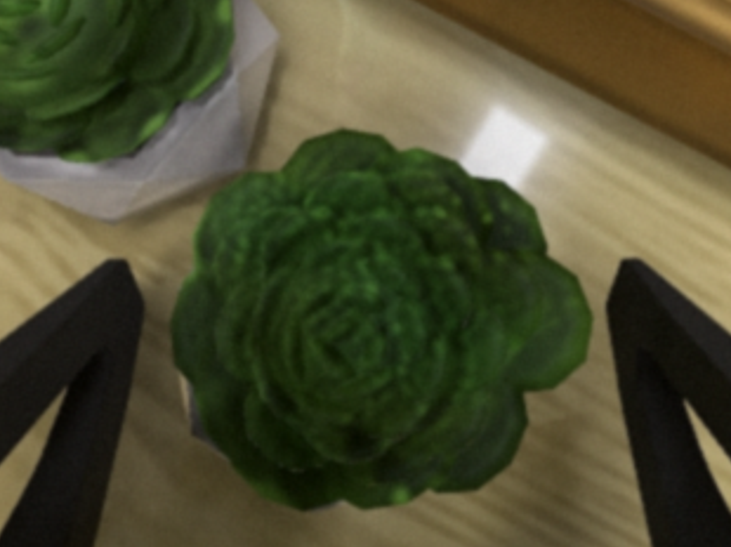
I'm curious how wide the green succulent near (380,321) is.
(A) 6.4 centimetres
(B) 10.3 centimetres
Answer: (A) 6.4 centimetres
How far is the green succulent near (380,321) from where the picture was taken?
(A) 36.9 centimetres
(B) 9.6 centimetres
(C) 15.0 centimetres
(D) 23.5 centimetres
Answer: (B) 9.6 centimetres
